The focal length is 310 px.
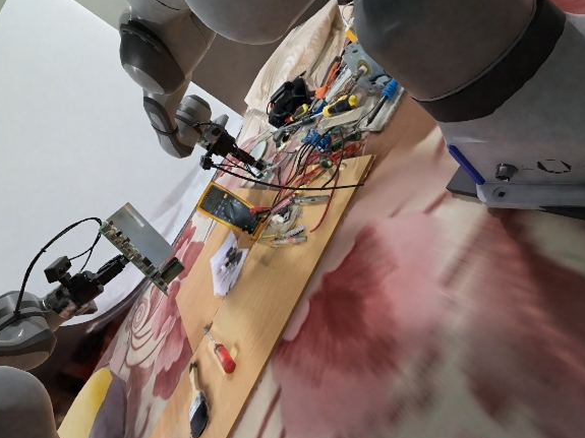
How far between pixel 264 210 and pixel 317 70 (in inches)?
21.86

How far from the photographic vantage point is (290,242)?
25.97 inches

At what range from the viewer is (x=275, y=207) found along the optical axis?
78.9 centimetres

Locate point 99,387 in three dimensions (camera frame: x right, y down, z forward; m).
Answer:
(-0.669, 0.579, 1.019)

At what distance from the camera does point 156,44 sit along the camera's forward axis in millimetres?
400

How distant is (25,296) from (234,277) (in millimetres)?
485

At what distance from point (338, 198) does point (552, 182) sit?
1.092 feet

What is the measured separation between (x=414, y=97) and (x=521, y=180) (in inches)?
5.37

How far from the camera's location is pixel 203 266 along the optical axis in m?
1.090

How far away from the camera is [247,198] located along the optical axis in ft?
3.510

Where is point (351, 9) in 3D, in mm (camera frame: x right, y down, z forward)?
(200, -742, 1099)

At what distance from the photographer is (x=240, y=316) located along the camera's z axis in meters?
0.694

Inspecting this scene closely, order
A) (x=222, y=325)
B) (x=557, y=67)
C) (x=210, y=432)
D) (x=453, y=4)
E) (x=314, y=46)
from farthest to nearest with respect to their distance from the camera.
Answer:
(x=314, y=46)
(x=222, y=325)
(x=210, y=432)
(x=557, y=67)
(x=453, y=4)

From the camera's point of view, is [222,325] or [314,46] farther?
[314,46]

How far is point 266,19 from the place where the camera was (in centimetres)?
19.5

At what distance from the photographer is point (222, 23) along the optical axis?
0.655 feet
